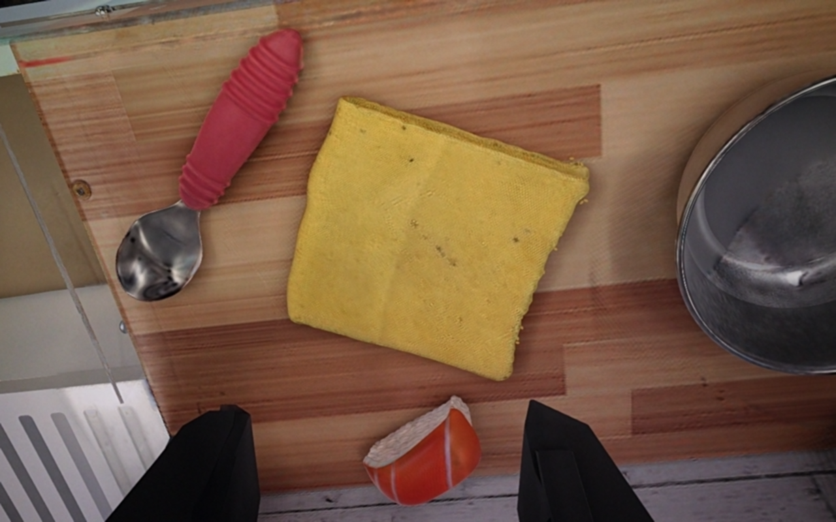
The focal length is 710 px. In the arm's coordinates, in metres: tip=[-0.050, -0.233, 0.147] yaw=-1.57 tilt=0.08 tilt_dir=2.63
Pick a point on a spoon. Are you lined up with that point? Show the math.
Spoon: pixel (264, 84)
Where the gripper would land: (418, 166)
Gap right in the picture ~ -0.056 m
Gap up in the picture ~ 0.031 m
Picture right, in the arm's axes = (cos(yaw), sin(yaw)) = (cos(-1.57), sin(-1.57)) = (0.001, -1.000)
Picture up, in the arm's axes = (-sin(yaw), cos(yaw)) = (1.000, 0.001)
Move = gap right * picture right + gap up * picture up = -0.056 * (0.001, -1.000) + 0.031 * (1.000, 0.001) = (0.031, 0.056) m
Goal = tip + move = (-0.050, -0.233) + (0.031, 0.056) = (-0.019, -0.177) m
Distance to move = sqrt(0.031**2 + 0.056**2) = 0.064 m
Lined up (within 0.02 m)? 0.064 >= 0.02, so no
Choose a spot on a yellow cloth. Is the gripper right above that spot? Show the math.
Yellow cloth: pixel (447, 213)
Where the gripper would land: (418, 166)
Gap right in the picture ~ 0.012 m
Gap up in the picture ~ -0.020 m
Picture right, in the arm's axes = (cos(yaw), sin(yaw)) = (cos(-1.57), sin(-1.57)) = (0.001, -1.000)
Picture up, in the arm's axes = (-sin(yaw), cos(yaw)) = (1.000, 0.001)
Move = gap right * picture right + gap up * picture up = 0.012 * (0.001, -1.000) + (-0.020) * (1.000, 0.001) = (-0.020, -0.012) m
Goal = tip + move = (-0.050, -0.233) + (-0.020, -0.012) = (-0.070, -0.245) m
Distance to move = sqrt((-0.020)**2 + (-0.012)**2) = 0.023 m
Lined up (within 0.02 m)? 0.023 >= 0.02, so no
